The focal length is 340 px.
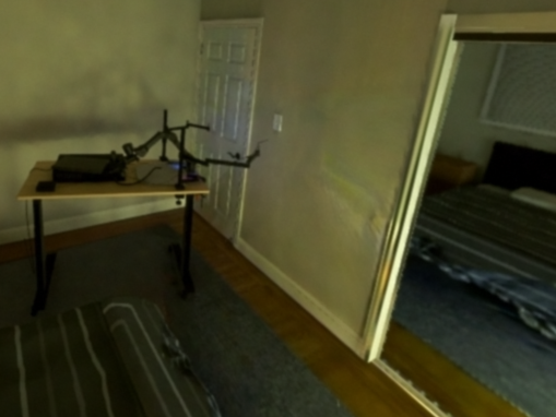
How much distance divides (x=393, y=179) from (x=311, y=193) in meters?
0.599

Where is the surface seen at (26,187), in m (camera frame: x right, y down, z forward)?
(-1.588, -0.123, 1.854)

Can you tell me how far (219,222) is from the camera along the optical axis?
357.3cm

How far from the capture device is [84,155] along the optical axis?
7.407 ft

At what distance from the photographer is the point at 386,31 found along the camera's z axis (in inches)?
76.56

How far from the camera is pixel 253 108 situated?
9.246 feet

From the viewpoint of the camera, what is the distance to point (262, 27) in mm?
2532

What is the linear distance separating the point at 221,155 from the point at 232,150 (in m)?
0.201

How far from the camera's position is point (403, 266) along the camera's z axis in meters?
2.346

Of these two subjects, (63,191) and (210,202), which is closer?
(63,191)

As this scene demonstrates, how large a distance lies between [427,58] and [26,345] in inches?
95.65

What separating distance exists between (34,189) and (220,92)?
1881mm

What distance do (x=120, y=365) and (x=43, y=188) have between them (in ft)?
3.567

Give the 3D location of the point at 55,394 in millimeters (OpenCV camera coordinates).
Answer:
(-949, 770, 1432)

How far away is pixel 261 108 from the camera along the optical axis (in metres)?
2.755

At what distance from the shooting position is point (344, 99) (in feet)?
7.315

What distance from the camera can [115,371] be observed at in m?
1.607

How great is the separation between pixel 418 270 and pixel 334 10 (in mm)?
1594

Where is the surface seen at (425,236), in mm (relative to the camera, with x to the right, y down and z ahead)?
(732, 91, 2205)
